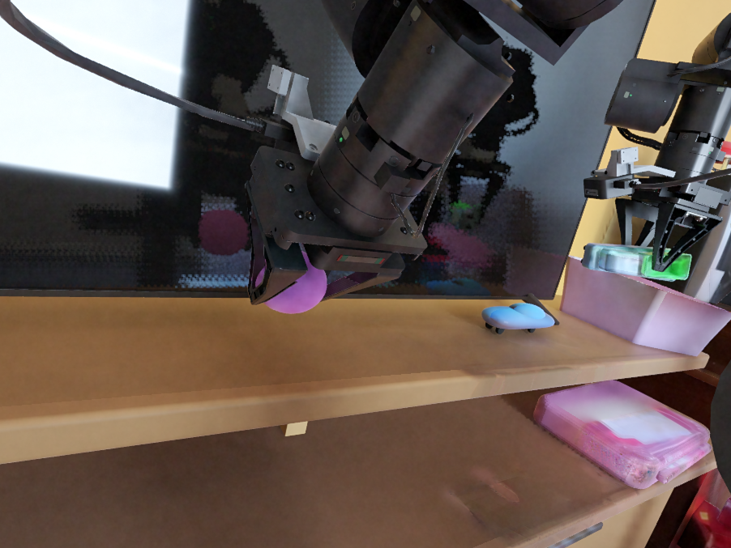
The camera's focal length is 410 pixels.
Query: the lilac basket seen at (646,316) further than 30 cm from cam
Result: yes
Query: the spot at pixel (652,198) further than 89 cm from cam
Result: no
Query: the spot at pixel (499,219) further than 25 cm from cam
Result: yes
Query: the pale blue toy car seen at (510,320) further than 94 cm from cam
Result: no
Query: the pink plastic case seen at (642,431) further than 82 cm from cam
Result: no
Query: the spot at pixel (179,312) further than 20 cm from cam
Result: yes
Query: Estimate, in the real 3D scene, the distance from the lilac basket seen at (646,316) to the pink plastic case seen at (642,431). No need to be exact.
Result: 17 cm
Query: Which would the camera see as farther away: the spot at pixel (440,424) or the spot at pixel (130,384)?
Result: the spot at pixel (440,424)
